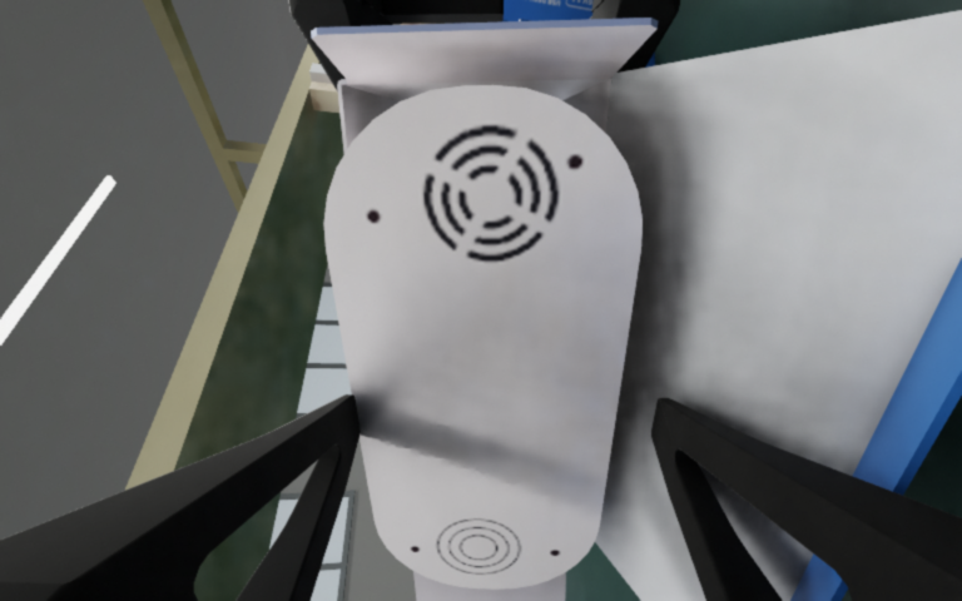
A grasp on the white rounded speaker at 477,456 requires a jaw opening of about 8 centimetres.
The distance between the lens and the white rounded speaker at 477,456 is 12 centimetres.
